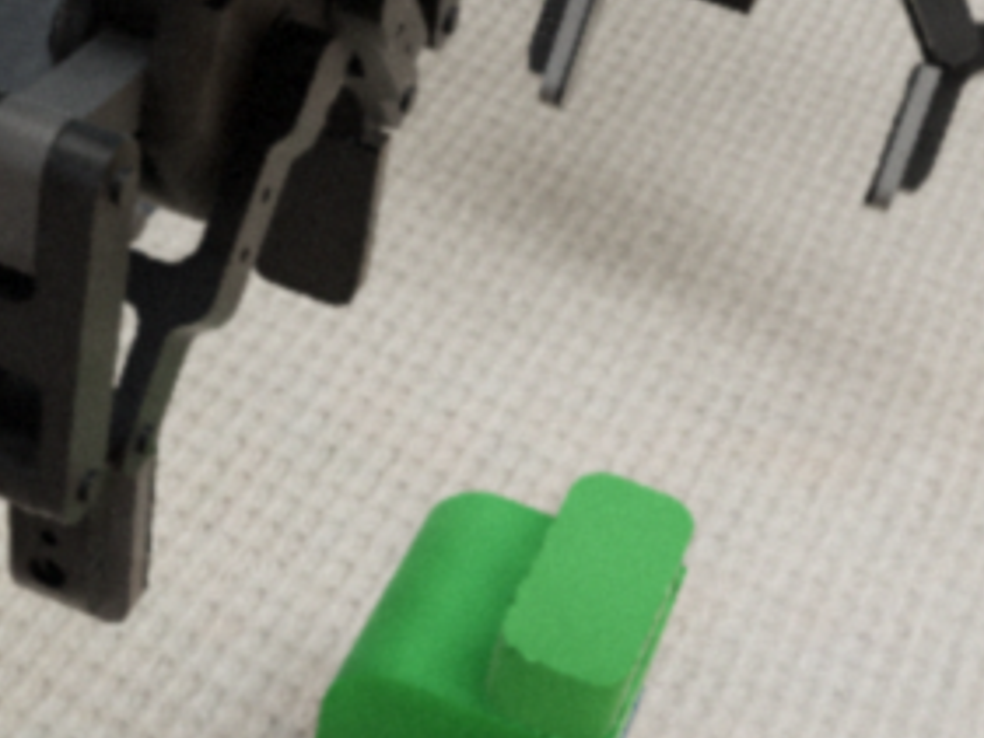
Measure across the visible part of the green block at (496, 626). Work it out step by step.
Actual size ~ 6.3 cm
Opposite edges: (388, 581), (643, 688)
Apparent size = sqrt((643 - 388)**2 + (688 - 581)**2) = 277 px
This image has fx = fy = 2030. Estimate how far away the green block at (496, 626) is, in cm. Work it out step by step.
Depth = focal length * actual size / apparent size = 2030 * 6.3 / 277 = 46.2 cm
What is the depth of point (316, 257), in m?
0.38
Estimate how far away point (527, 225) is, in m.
0.67
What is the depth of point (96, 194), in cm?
24.3
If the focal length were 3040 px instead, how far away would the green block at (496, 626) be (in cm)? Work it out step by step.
Depth = focal length * actual size / apparent size = 3040 * 6.3 / 277 = 69.1 cm
